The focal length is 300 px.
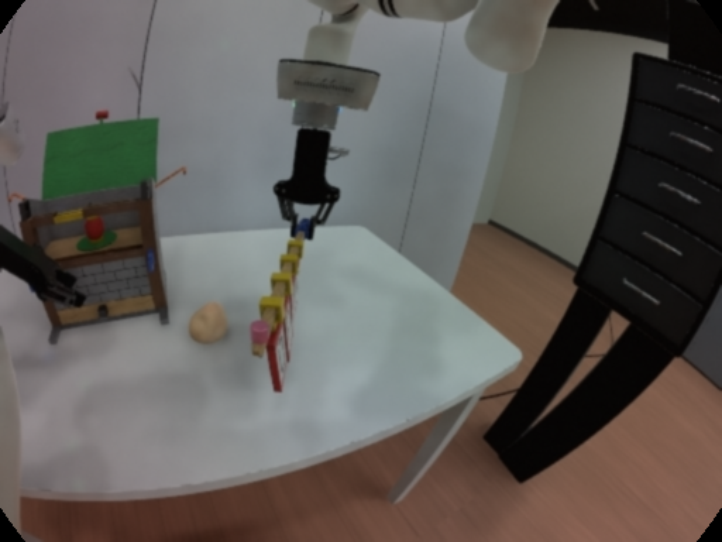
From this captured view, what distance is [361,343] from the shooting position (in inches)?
16.73

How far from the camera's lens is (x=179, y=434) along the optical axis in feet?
0.776

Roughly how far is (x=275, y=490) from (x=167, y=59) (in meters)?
1.228

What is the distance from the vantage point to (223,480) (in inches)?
8.30

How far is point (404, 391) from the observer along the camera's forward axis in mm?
354

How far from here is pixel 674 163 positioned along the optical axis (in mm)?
372

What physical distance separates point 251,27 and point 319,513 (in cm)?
134.1

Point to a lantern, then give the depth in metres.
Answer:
(92, 235), 0.305 metres

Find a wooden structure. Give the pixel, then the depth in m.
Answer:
(120, 290), 0.334 m

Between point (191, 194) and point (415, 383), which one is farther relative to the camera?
point (191, 194)

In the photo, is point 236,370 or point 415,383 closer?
point 236,370

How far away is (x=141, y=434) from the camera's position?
0.717 ft

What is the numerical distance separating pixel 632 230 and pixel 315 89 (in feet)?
2.460

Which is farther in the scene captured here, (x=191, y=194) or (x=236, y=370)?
(x=191, y=194)

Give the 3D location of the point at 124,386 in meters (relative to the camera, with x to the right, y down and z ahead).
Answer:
(-0.285, 0.139, 0.260)

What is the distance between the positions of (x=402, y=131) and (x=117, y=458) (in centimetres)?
94.7

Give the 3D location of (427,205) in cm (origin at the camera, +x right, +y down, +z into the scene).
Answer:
(23.8, -23.3, 102.0)

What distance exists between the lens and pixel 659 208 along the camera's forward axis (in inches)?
16.91

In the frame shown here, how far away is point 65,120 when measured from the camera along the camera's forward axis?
1.164 feet
